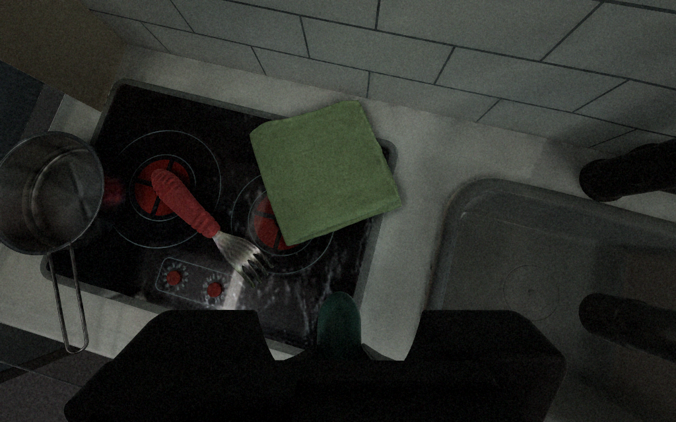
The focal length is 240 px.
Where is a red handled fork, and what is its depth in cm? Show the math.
Location: (189, 212)
Endpoints: (154, 170), (249, 261)
Apparent size = √((249 − 154)² + (261 − 170)²) = 132 px
Physical size ≈ 11.3 cm
Depth = focal length × physical size / apparent size = 240 × 11.3 / 132 = 20.5 cm
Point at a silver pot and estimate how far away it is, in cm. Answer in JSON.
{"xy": [45, 196], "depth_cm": 21.7}
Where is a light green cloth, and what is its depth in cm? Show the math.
Location: (312, 169)
Endpoints: (266, 188), (381, 148)
Apparent size = √((381 − 266)² + (188 − 148)²) = 122 px
Physical size ≈ 10.5 cm
Depth = focal length × physical size / apparent size = 240 × 10.5 / 122 = 20.7 cm
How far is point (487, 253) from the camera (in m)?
0.265
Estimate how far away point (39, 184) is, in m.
0.219
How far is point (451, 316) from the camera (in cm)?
4.5
